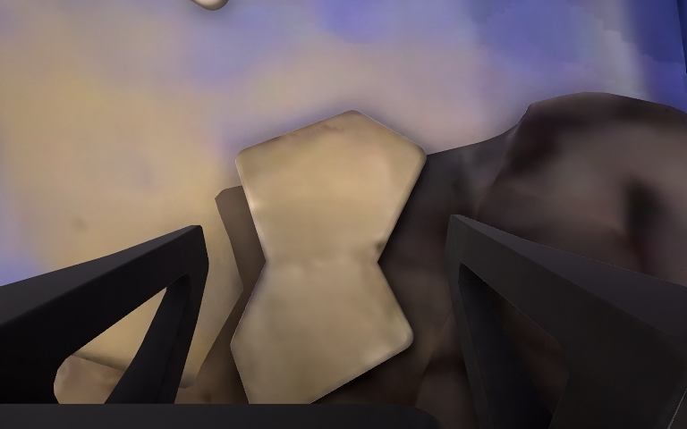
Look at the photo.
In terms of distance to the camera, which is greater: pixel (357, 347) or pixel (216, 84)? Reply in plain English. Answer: Pixel (216, 84) is the more distant one.
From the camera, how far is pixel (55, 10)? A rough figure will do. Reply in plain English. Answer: It's about 15 centimetres away.
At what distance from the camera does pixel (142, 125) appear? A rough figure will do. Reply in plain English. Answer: Estimated at 14 centimetres.
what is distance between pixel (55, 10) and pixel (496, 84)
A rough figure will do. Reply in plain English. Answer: About 15 centimetres apart.
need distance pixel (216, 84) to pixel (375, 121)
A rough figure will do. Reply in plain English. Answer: Around 6 centimetres, point to point.
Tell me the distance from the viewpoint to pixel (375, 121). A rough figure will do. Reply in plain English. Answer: Approximately 13 centimetres.
